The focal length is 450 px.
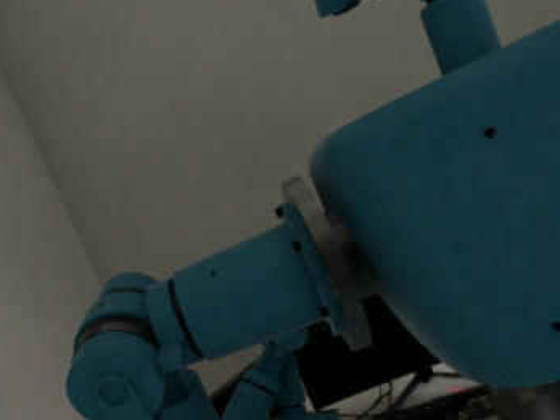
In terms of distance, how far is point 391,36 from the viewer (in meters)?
1.344

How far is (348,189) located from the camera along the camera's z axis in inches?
15.77

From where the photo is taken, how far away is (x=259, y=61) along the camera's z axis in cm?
132.0

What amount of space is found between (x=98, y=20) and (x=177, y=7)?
0.718 feet

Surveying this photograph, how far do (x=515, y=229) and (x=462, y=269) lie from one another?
0.040m

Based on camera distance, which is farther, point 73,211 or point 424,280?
point 73,211

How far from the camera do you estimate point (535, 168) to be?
1.242ft

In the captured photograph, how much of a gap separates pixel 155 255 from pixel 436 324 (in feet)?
3.339

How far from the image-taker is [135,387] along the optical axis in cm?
37.6

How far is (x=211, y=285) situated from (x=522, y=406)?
297 millimetres

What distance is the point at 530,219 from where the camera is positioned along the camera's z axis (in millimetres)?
379

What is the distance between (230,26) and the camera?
1.316 m

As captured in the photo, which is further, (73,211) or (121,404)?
(73,211)

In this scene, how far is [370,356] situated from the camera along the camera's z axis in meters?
1.063

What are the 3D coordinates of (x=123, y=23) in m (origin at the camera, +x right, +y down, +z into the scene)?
(-0.447, -0.492, 1.295)

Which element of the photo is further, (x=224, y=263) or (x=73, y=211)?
(x=73, y=211)

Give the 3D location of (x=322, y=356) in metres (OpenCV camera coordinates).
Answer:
(0.083, 0.338, 1.038)

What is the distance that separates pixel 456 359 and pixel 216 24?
1127mm

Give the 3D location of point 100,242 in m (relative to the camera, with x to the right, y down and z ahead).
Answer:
(-0.541, 0.097, 1.280)

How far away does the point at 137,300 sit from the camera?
1.470ft

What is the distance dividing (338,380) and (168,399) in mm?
591
